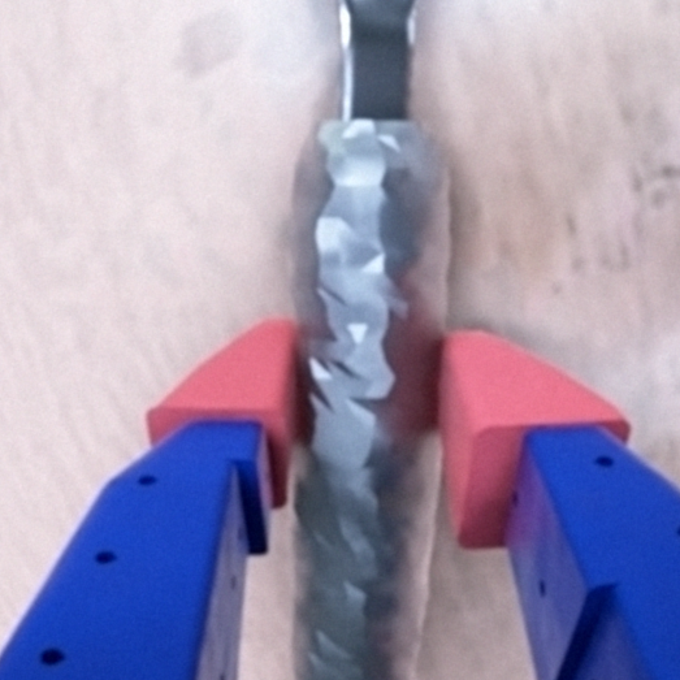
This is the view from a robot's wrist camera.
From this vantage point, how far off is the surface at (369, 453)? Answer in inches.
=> 2.9 in.
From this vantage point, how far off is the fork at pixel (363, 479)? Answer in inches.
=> 3.0 in.
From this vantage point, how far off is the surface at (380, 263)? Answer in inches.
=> 2.7 in.
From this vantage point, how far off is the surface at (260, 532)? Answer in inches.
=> 2.5 in.
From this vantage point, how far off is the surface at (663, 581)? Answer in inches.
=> 1.6 in.
